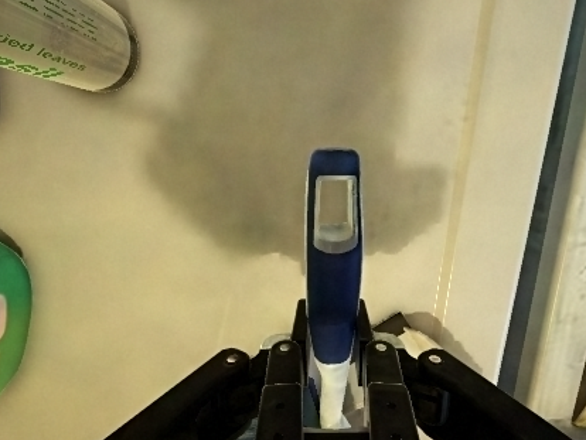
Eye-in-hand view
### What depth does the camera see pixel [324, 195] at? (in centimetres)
Roughly 17.9 centimetres.

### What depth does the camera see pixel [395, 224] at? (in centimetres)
Roughly 17.7 centimetres.

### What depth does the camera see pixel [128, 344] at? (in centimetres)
Roughly 21.7 centimetres.

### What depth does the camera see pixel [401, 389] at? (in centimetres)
Roughly 8.3 centimetres.

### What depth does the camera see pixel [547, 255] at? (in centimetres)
Roughly 26.1 centimetres.

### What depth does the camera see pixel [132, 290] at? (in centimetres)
Roughly 20.7 centimetres.

